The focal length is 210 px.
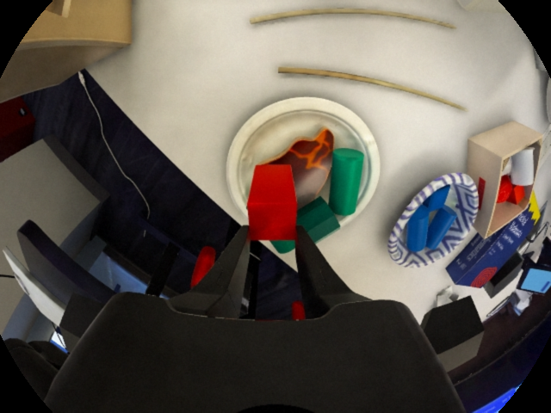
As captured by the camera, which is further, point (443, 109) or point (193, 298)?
point (443, 109)

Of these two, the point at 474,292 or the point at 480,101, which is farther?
the point at 474,292

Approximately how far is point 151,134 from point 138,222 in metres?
1.172

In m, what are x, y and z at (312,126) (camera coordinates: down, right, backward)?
(-0.074, 0.034, -0.180)

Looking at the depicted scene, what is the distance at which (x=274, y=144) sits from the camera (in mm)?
192

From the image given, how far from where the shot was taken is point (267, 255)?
1.343m

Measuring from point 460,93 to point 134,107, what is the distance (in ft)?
1.175

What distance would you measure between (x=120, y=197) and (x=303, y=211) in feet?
4.470

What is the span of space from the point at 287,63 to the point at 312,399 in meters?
0.197

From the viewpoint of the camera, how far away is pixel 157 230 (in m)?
1.127

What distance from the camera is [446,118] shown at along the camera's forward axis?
0.545 ft

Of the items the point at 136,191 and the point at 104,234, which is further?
the point at 104,234

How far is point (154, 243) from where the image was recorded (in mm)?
1308

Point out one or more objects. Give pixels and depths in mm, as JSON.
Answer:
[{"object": "red block", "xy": [268, 186], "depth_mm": 137}, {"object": "white rectangular panel", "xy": [58, 303], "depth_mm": 122}, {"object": "green cylinder", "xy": [343, 200], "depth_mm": 189}]

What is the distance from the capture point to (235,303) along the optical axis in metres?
0.100

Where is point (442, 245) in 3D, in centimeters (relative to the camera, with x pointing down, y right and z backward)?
(5.8, 24.9, -23.8)

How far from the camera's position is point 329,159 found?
0.186 m

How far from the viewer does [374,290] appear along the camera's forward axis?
335 mm
